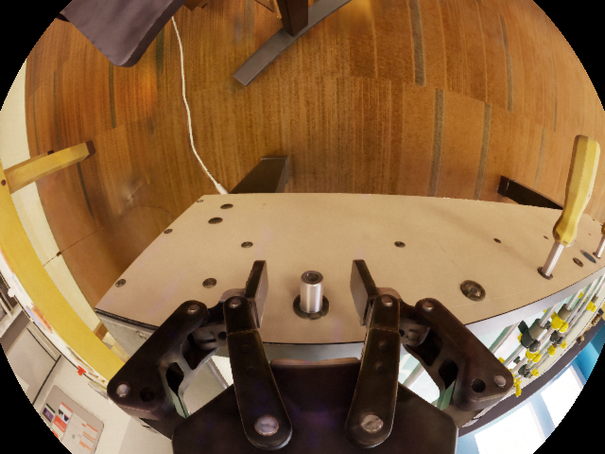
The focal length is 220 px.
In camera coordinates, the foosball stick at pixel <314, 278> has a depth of 146 millimetres.
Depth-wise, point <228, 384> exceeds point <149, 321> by 37 millimetres.
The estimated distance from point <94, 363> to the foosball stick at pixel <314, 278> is 1197 millimetres.
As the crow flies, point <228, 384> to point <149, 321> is 99 millimetres.
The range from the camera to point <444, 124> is 803 millimetres.
